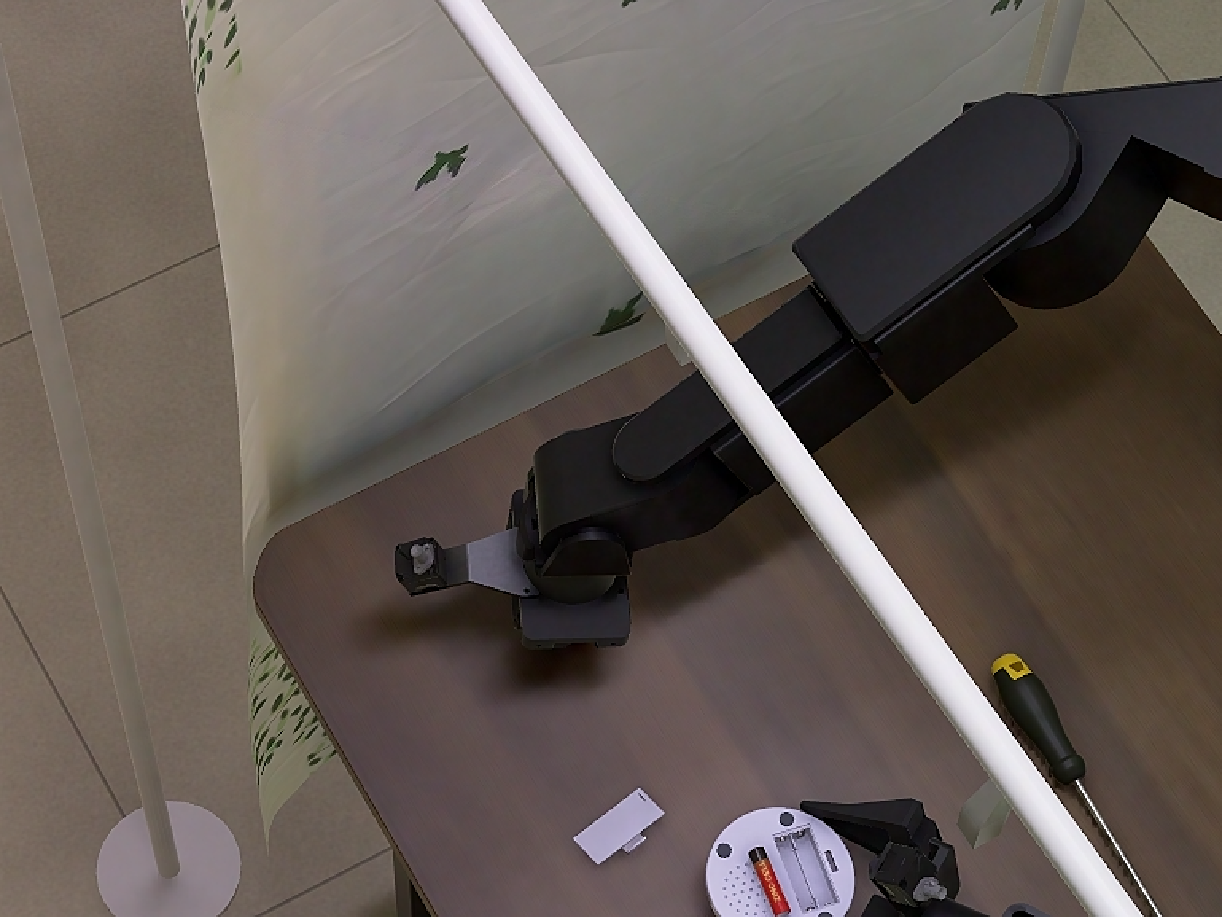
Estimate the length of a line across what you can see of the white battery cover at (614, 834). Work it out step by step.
Actual size ~ 5.3 cm
Opposite edges: (588, 855), (655, 804)
Size in the image = sqrt((655 - 588)**2 + (855 - 804)**2) = 84 px
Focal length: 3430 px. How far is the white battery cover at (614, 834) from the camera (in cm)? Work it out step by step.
Depth = focal length * actual size / size in the image = 3430 * 5.3 / 84 = 216.4 cm
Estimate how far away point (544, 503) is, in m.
1.98
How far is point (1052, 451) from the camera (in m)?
2.24
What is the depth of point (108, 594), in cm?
238.5
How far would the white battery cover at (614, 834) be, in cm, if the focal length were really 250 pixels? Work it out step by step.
Depth = focal length * actual size / size in the image = 250 * 5.3 / 84 = 15.8 cm
